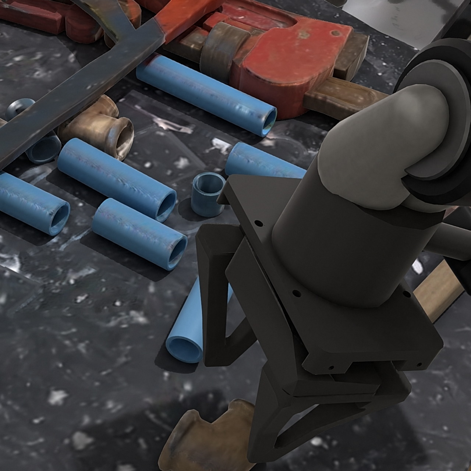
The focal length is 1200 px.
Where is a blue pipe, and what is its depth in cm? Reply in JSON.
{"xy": [160, 75], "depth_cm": 75.9}
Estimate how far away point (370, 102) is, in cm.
75.5
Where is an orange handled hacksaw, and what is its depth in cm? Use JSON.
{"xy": [102, 81], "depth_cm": 72.2}
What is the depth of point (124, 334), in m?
0.636
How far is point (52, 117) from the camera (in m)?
0.698
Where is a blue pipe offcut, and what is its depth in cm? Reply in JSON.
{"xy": [23, 194], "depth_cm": 67.0}
